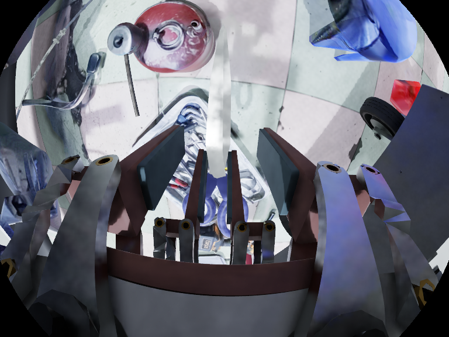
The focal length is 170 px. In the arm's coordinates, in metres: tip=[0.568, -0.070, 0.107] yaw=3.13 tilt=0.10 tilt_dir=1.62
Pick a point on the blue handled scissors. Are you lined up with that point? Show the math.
Blue handled scissors: at (215, 107)
Going straight down, the gripper lands at: (221, 127)
Error right in the picture ≈ -0.006 m
Error up in the picture ≈ 0.016 m
Picture right, in the arm's axes = (cos(yaw), sin(yaw)) = (cos(3.13), sin(3.13)) = (-1.000, 0.012)
Picture up, in the arm's axes = (-sin(yaw), cos(yaw)) = (-0.012, -1.000)
Move = error right × picture right + error up × picture up = -0.006 × (-1.000, 0.012) + 0.016 × (-0.012, -1.000) = (0.006, -0.016) m
New position = tip + move = (0.568, -0.070) + (0.006, -0.016) = (0.574, -0.086) m
Length of the move = √(0.006² + (-0.016)²) = 0.017 m
Lined up (within 0.02 m)? 0.017 < 0.02, so yes
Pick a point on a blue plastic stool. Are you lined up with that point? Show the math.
Blue plastic stool: at (345, 34)
Going straight down, the gripper lands at: (221, 127)
Error right in the picture ≈ 0.175 m
Error up in the picture ≈ 0.138 m
Picture right, in the arm's axes = (cos(yaw), sin(yaw)) = (cos(3.13), sin(3.13)) = (-1.000, 0.012)
Picture up, in the arm's axes = (-sin(yaw), cos(yaw)) = (-0.012, -1.000)
Move = error right × picture right + error up × picture up = 0.175 × (-1.000, 0.012) + 0.138 × (-0.012, -1.000) = (-0.177, -0.136) m
New position = tip + move = (0.568, -0.070) + (-0.177, -0.136) = (0.391, -0.206) m
Length of the move = √((-0.177)² + (-0.136)²) = 0.223 m
Lined up (within 0.02 m)? 0.223 ≥ 0.02, so no
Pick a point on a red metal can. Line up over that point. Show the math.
Red metal can: at (163, 33)
Going straight down, the gripper lands at: (221, 127)
Error right in the picture ≈ -0.075 m
Error up in the picture ≈ 0.099 m
Picture right, in the arm's axes = (cos(yaw), sin(yaw)) = (cos(3.13), sin(3.13)) = (-1.000, 0.012)
Picture up, in the arm's axes = (-sin(yaw), cos(yaw)) = (-0.012, -1.000)
Move = error right × picture right + error up × picture up = -0.075 × (-1.000, 0.012) + 0.099 × (-0.012, -1.000) = (0.074, -0.100) m
New position = tip + move = (0.568, -0.070) + (0.074, -0.100) = (0.642, -0.170) m
Length of the move = √(0.074² + (-0.100)²) = 0.124 m
Lined up already (within 0.02 m)? 0.124 ≥ 0.02, so no
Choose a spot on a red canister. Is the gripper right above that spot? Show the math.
Red canister: at (121, 34)
Going straight down, the gripper lands at: (221, 127)
Error right in the picture ≈ -0.122 m
Error up in the picture ≈ 0.105 m
Picture right, in the arm's axes = (cos(yaw), sin(yaw)) = (cos(3.13), sin(3.13)) = (-1.000, 0.012)
Picture up, in the arm's axes = (-sin(yaw), cos(yaw)) = (-0.012, -1.000)
Move = error right × picture right + error up × picture up = -0.122 × (-1.000, 0.012) + 0.105 × (-0.012, -1.000) = (0.121, -0.106) m
New position = tip + move = (0.568, -0.070) + (0.121, -0.106) = (0.689, -0.176) m
Length of the move = √(0.121² + (-0.106)²) = 0.161 m
Lined up (within 0.02 m)? 0.161 ≥ 0.02, so no
